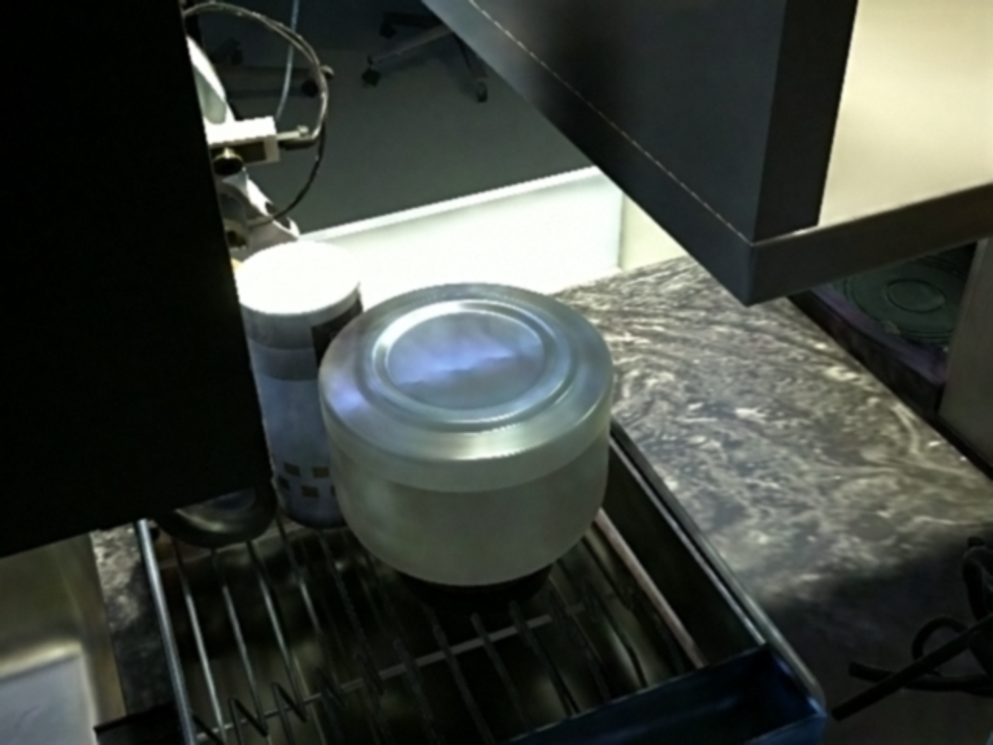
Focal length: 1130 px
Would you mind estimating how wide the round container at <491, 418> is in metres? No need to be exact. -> 0.15m
